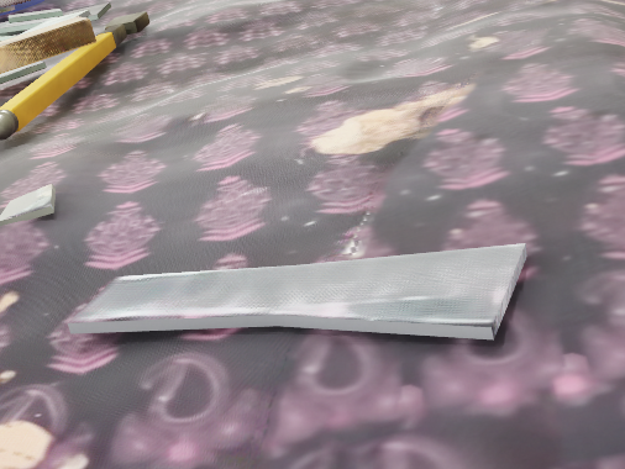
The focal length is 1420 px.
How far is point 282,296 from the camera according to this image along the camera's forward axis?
1.040ft

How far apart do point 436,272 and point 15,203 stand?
167 mm

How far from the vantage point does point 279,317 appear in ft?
1.013

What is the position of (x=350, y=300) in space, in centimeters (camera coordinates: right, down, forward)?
(0.8, 1.4, 30.7)

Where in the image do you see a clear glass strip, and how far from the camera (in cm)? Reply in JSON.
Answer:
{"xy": [332, 301], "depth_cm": 30.9}

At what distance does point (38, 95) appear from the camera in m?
0.547

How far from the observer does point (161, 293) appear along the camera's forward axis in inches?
13.18

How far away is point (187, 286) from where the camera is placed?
0.335 meters

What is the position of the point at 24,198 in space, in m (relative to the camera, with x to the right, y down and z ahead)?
(-0.087, -0.011, 0.431)

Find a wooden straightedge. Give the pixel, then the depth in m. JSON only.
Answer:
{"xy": [61, 33], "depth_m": 0.612}

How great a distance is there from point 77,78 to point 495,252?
0.315 meters

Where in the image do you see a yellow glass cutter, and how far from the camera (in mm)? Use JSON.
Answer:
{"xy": [31, 95], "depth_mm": 541}

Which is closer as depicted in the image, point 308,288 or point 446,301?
point 446,301

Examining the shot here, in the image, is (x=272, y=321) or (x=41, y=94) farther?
(x=41, y=94)

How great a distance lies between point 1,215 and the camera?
0.419m

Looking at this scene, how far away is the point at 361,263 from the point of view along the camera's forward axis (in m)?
0.324

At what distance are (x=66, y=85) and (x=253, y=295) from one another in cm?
27.8

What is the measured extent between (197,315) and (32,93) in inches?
9.84

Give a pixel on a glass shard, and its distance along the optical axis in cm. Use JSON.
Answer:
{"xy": [46, 196], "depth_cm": 42.4}

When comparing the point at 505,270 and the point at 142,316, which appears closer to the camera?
the point at 505,270

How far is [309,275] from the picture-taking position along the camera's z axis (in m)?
0.324
